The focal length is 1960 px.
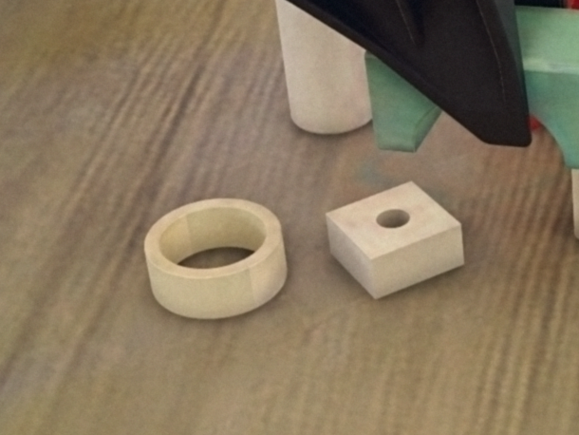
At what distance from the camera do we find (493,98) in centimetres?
46.8

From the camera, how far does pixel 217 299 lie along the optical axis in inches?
21.92

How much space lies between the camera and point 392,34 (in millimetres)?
468

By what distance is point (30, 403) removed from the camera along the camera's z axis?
0.539 m

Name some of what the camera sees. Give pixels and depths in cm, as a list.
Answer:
- small square block (398, 224): 57.4 cm
- wooden ring (170, 289): 56.0 cm

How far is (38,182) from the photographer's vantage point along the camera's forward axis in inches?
24.97

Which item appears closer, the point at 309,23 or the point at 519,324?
the point at 519,324

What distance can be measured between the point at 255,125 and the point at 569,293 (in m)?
0.142

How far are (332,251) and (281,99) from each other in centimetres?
9.7

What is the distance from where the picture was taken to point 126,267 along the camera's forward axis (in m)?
0.588

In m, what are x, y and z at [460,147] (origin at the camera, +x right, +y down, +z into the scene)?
(0.054, -0.022, 0.622)

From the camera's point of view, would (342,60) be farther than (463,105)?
Yes

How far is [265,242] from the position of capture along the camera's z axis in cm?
56.3

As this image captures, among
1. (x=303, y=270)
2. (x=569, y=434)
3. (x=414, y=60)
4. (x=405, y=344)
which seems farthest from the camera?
(x=303, y=270)

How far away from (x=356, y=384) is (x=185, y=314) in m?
0.061

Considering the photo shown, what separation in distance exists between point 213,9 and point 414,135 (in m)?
0.245

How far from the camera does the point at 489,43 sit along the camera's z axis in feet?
1.504

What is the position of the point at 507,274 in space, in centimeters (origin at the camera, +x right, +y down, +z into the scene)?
(6.3, 1.6, 56.3)
